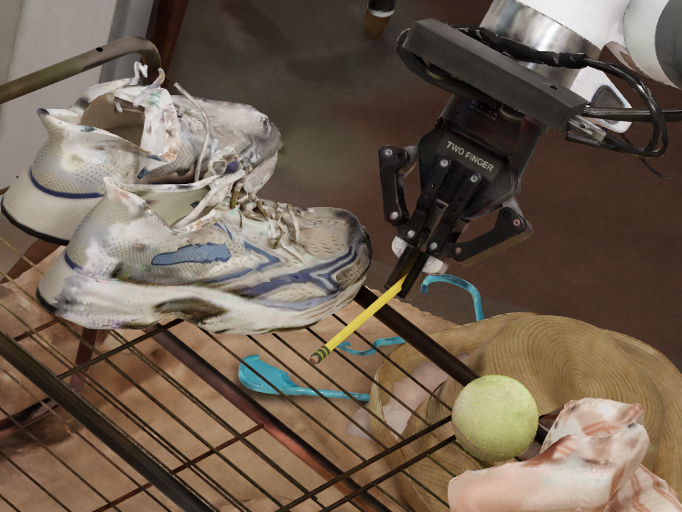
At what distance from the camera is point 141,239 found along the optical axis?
7.601 feet

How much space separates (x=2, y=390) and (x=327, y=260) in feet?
1.568

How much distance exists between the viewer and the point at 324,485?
90.07 inches

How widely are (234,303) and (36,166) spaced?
18.4cm

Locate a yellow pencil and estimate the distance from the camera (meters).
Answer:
[357,322], 2.291 meters

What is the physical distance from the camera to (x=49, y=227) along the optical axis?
2.401 meters

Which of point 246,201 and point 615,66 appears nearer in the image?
point 615,66

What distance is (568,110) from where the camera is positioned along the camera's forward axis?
2.228 m

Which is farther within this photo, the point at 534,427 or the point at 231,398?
the point at 231,398

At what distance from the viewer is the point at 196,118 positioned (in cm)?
247.2

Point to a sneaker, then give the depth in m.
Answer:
(284,257), 2.396 m

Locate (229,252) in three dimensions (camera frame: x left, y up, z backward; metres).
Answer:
(0.083, 0.003, -2.363)

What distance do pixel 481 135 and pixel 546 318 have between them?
1.682 ft

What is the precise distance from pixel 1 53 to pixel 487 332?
1.404 metres

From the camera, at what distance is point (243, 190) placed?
7.828ft

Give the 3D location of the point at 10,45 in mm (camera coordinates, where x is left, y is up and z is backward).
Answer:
(431, 275, -4146)

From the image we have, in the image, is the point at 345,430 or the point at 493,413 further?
the point at 345,430

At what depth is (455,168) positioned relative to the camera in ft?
7.673

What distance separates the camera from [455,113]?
2.324 m

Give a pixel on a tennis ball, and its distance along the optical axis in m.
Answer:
(494, 409), 2.322 m
